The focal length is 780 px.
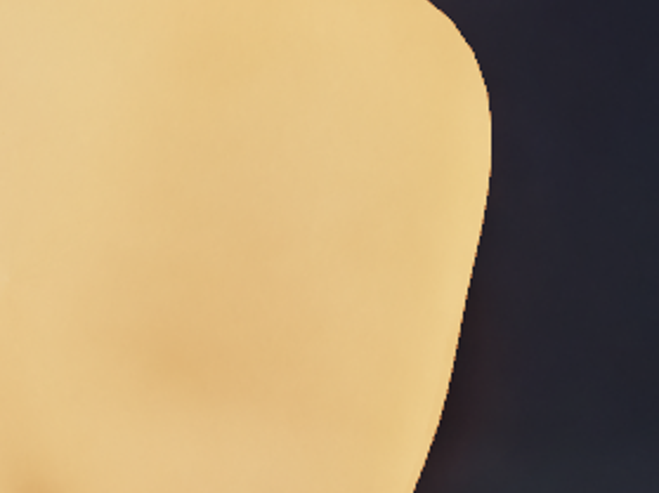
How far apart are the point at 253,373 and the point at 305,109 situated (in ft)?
0.170

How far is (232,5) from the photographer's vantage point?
0.128 meters

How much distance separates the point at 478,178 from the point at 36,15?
8.7 centimetres

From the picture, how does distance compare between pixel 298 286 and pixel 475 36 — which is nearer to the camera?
pixel 475 36

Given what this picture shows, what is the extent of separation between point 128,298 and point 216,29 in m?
0.055

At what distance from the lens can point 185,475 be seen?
163 mm

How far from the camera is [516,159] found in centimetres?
12.4

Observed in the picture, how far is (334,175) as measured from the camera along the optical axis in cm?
13.3

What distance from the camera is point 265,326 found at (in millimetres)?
143

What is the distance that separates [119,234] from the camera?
5.66 inches

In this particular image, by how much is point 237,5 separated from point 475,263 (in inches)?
2.38

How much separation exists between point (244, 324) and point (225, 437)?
28mm

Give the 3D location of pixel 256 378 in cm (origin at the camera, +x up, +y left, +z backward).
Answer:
(-2.6, 1.4, -14.8)

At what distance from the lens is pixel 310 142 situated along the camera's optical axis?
0.131 metres

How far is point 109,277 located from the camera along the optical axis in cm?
14.6

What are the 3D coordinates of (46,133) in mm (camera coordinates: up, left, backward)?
(21, 54, -141)

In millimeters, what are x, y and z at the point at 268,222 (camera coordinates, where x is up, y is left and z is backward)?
(4, 11, -138)

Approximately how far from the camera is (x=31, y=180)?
143 millimetres
